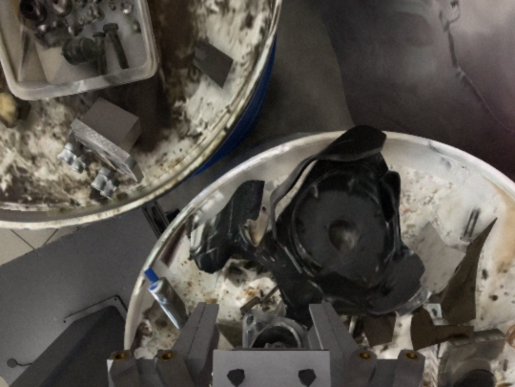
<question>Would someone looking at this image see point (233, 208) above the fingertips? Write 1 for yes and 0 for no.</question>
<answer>1.</answer>
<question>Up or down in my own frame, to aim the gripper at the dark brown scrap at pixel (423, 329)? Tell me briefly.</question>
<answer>Move the gripper down.</answer>
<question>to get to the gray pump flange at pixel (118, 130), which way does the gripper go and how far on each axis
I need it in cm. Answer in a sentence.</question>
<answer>Getting the fingertips onto the gray pump flange at pixel (118, 130) requires moving 14.5 cm left, 11.9 cm up and 17.1 cm forward.</answer>
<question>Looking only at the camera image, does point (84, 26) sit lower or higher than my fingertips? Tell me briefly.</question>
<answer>In the camera image, point (84, 26) appears higher than the fingertips.</answer>
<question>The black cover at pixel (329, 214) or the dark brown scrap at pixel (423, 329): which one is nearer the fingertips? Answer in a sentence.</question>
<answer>Measured against the black cover at pixel (329, 214) and the dark brown scrap at pixel (423, 329), the gripper tips sit closer to the black cover.</answer>
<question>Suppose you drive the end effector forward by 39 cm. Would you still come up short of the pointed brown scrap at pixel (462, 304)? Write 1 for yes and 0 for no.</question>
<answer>0</answer>
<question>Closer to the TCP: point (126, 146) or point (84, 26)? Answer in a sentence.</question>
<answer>Given point (126, 146) and point (84, 26), the closer one to the gripper is point (126, 146).</answer>
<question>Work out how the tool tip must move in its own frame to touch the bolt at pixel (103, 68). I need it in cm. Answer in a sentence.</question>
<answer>Relative to the gripper's fingertips, the bolt at pixel (103, 68) is positioned 17.0 cm left, 18.5 cm up and 20.4 cm forward.</answer>
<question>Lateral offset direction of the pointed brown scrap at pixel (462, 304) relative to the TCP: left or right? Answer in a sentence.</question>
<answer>The pointed brown scrap at pixel (462, 304) is positioned to the gripper's right.</answer>
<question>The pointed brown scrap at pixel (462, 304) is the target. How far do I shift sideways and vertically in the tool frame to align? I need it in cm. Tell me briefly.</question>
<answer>It's 25.9 cm right and 9.5 cm down.</answer>
